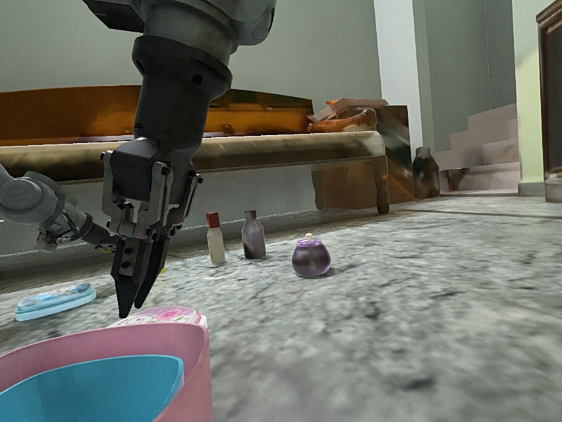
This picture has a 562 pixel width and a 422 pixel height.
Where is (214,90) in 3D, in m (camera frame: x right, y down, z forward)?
(-0.050, -0.092, 0.229)

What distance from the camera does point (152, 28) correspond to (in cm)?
20.6

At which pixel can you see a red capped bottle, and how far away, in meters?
(217, 257), 0.890 meters

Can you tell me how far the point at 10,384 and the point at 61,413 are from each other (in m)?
0.043

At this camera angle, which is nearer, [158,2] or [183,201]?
[158,2]

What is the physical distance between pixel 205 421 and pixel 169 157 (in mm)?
178

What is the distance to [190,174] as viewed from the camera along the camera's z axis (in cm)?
26.1

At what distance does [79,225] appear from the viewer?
703 millimetres

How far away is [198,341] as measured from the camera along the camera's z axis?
0.242 meters

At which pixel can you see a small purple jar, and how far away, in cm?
(303, 264), 65.1 cm

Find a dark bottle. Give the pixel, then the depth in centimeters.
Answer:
(250, 247), 87.8 centimeters

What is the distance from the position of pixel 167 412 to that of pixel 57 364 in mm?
167

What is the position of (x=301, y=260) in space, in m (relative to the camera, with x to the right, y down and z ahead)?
(0.046, 0.110, 0.654)

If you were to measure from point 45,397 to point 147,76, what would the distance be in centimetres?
25.5

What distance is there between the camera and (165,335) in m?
0.256

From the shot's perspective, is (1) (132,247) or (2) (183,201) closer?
(1) (132,247)

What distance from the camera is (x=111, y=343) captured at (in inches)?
10.27

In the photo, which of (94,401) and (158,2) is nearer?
(158,2)

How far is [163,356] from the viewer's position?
0.240m

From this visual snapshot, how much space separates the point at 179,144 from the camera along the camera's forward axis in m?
0.219
